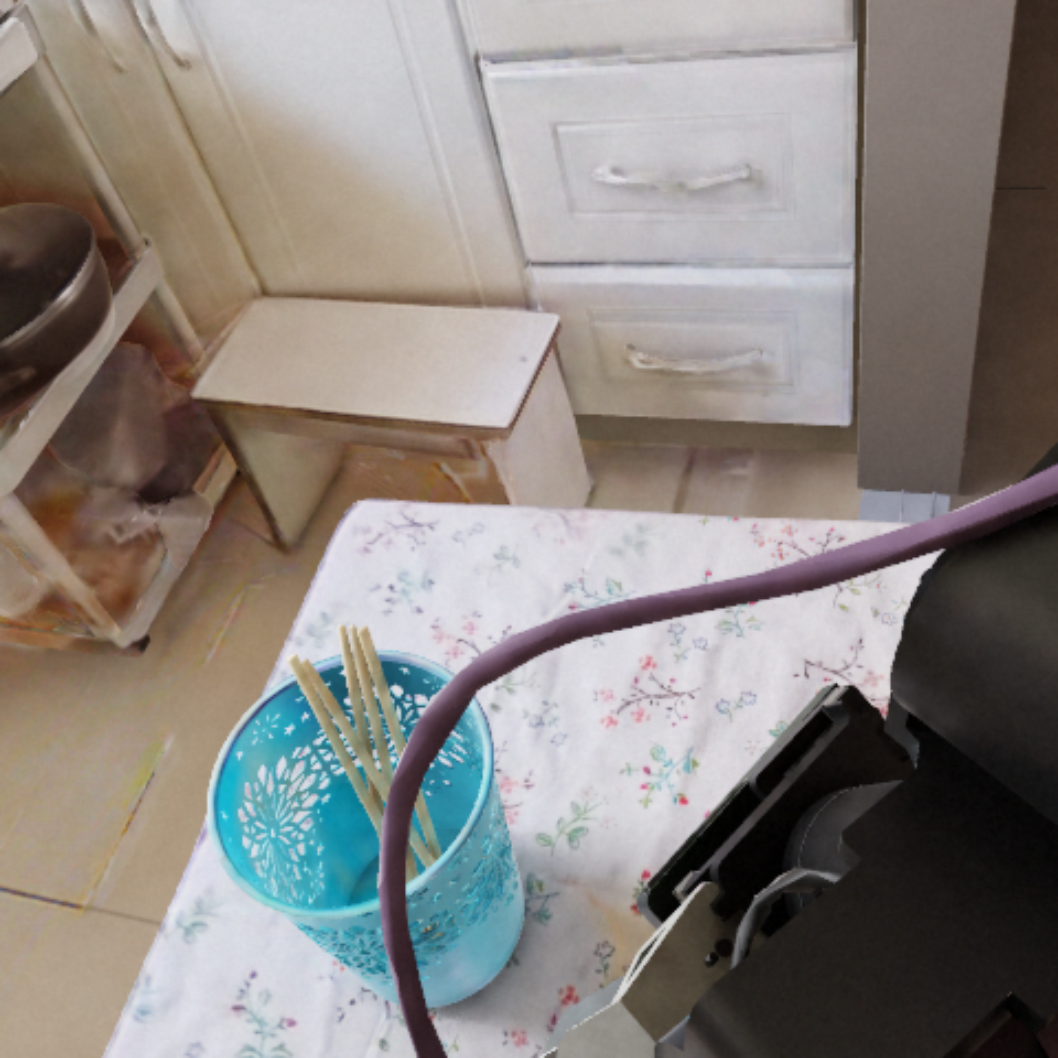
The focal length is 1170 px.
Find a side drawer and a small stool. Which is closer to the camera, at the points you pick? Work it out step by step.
Side drawer: at (691, 190), depth ≈ 106.4 cm
Small stool: at (362, 353), depth ≈ 121.5 cm
Comparison: 106.4 < 121.5
Closer: side drawer
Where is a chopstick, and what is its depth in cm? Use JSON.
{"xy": [362, 790], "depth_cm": 57.0}
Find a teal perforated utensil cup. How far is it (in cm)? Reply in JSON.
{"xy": [333, 913], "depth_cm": 47.5}
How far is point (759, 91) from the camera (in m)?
0.972
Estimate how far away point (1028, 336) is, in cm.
139.0
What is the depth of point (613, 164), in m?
1.065
